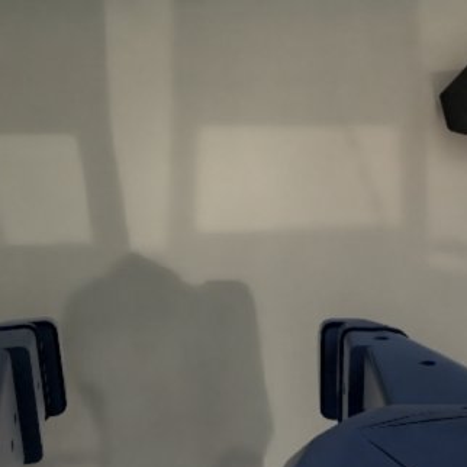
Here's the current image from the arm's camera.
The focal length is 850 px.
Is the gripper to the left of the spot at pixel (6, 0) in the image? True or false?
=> False.
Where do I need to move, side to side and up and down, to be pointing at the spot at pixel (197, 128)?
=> Left: 0.2 inches / up: 0.8 inches.
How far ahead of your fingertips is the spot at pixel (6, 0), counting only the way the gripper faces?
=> About 2.4 inches.
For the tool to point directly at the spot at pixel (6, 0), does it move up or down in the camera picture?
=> Up.
